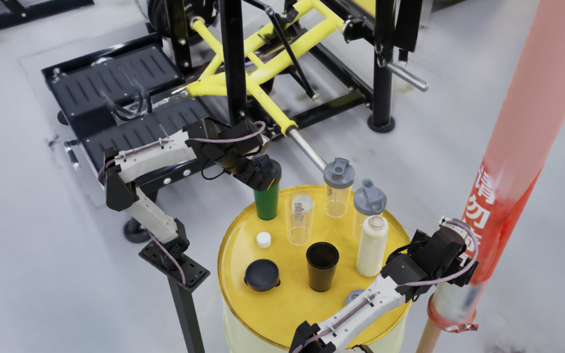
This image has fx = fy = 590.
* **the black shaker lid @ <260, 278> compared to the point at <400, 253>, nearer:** The point at <400, 253>
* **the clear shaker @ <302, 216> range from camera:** 1.6 meters
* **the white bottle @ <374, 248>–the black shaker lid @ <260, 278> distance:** 0.3 meters
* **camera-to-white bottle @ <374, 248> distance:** 1.6 meters
